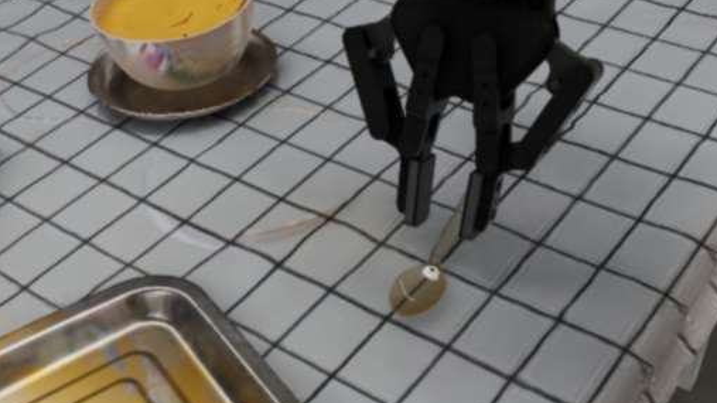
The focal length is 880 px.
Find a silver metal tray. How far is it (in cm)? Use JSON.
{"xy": [160, 399], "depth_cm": 44.5}
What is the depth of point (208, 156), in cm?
58.9
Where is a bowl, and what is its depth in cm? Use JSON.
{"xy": [194, 54], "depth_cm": 59.1}
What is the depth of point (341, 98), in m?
0.623
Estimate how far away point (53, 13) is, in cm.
74.6
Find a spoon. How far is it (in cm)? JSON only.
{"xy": [410, 284], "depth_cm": 48.7}
